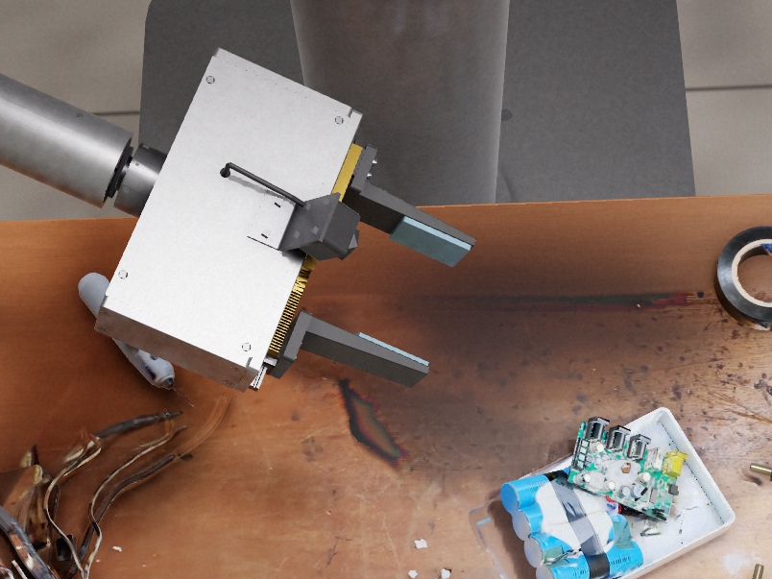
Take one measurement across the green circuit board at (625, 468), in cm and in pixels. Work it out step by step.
Actual size: about 4.6 cm
Endpoints: (611, 502), (640, 434)
Size in pixels = sqrt((640 - 611)^2 + (502 - 434)^2) = 74 px
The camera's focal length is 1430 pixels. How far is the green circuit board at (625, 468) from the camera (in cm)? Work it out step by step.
Depth = focal length * actual size / size in pixels = 1430 * 4.6 / 74 = 88.9 cm
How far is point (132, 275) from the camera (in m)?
0.688
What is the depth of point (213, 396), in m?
0.952
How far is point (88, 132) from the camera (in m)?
0.703
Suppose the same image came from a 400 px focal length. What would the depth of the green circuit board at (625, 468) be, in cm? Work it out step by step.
Depth = focal length * actual size / size in pixels = 400 * 4.6 / 74 = 24.9 cm
